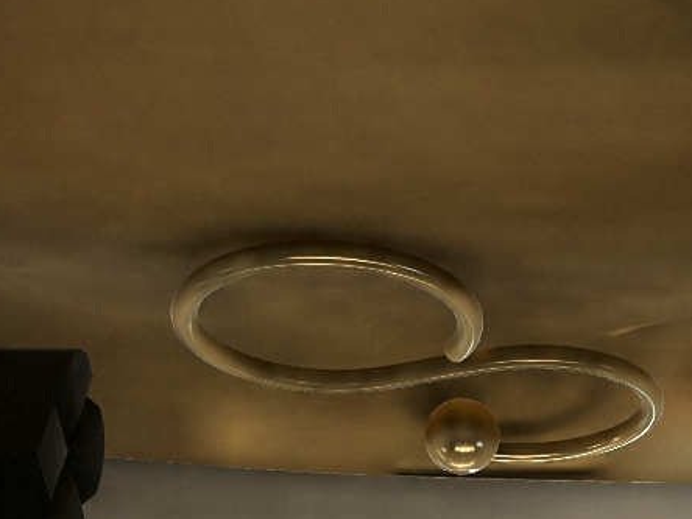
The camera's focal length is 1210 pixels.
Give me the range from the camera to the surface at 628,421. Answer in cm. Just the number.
16.4
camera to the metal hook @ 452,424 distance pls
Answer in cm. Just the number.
16.5
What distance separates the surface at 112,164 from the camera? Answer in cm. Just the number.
11.7
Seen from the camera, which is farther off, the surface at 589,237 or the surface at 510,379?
surface at 510,379
